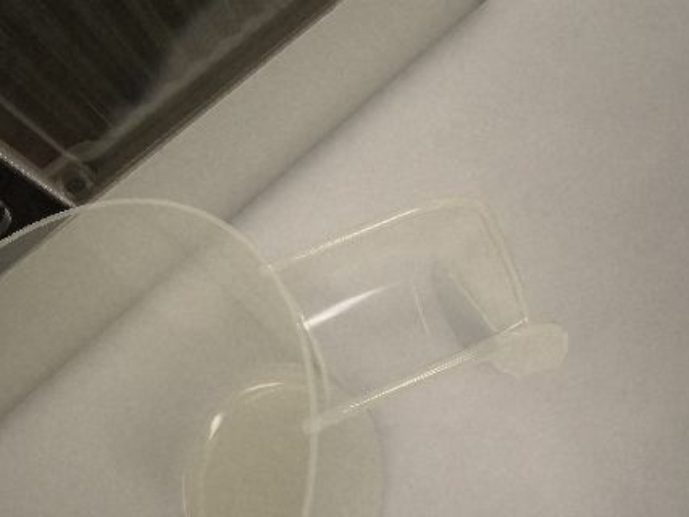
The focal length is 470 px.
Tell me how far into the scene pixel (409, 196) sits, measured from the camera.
~6.9 in
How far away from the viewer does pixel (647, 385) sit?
~5.0 in
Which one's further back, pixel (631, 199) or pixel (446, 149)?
pixel (446, 149)
